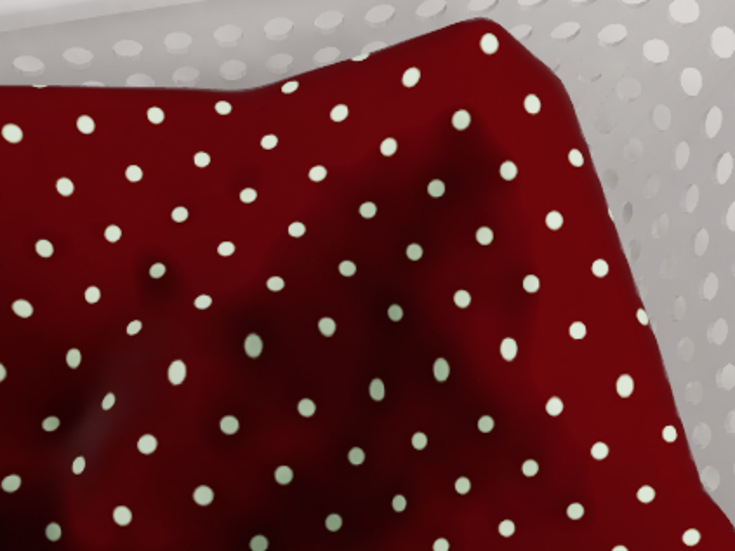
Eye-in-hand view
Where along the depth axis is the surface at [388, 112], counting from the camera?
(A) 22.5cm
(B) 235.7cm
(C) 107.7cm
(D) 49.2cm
A
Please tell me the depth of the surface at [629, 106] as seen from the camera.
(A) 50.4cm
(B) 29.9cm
B
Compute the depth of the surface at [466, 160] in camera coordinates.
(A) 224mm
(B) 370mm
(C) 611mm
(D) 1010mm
A
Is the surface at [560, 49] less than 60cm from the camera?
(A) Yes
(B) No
A
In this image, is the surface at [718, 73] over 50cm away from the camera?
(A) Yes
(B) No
B
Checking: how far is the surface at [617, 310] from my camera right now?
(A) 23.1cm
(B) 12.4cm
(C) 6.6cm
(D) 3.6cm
A
